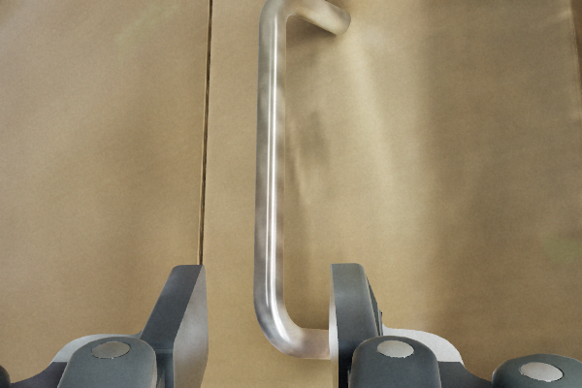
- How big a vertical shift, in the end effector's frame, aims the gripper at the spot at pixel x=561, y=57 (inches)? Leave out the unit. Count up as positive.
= +2.0
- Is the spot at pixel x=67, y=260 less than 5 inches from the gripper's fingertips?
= nope
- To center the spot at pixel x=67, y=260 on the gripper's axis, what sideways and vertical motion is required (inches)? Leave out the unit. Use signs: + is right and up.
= -4.4, -2.3
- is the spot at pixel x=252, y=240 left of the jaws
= yep
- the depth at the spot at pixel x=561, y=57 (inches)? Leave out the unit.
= 6.3
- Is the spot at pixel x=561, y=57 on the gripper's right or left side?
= right
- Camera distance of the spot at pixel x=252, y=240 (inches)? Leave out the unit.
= 9.3
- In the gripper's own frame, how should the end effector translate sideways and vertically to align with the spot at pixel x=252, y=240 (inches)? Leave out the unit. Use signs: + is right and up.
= -0.4, -0.6
